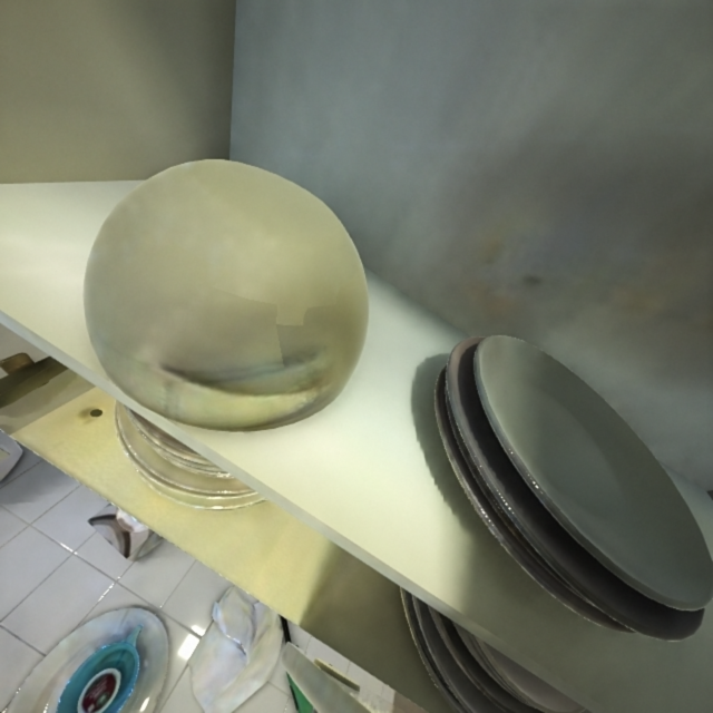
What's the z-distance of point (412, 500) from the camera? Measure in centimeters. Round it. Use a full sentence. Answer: In this image, the depth of point (412, 500) is roughly 14 centimeters.
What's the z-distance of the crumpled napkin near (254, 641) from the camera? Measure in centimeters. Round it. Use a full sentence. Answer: In this image, the depth of the crumpled napkin near (254, 641) is roughly 52 centimeters.
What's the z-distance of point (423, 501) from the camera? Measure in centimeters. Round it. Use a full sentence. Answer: In this image, the depth of point (423, 501) is roughly 14 centimeters.
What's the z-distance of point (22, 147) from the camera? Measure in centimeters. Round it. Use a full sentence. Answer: In this image, the depth of point (22, 147) is roughly 16 centimeters.
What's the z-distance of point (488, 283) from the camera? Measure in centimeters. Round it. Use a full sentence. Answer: In this image, the depth of point (488, 283) is roughly 26 centimeters.
